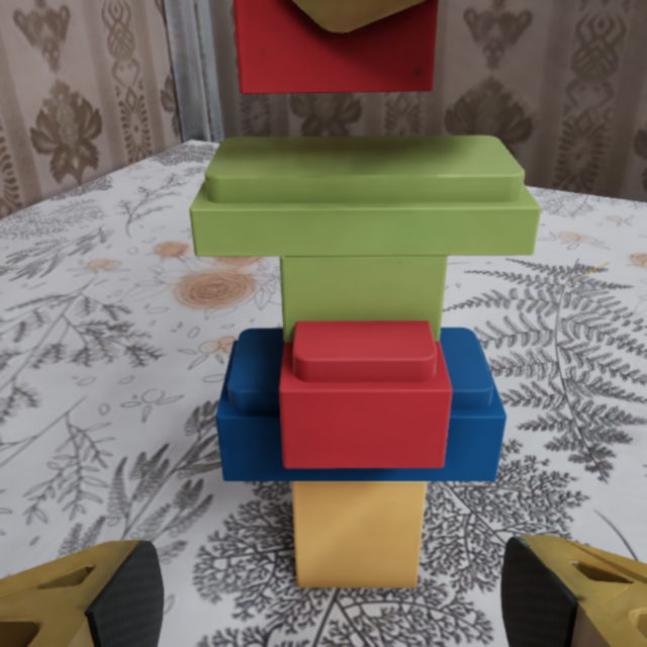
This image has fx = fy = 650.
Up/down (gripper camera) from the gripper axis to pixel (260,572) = down
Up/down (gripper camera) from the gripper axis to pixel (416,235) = up
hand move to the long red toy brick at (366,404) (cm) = 1 right, 1 up and 3 forward
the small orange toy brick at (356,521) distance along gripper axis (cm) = 5
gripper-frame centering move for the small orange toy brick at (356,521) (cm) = 1 right and 4 down
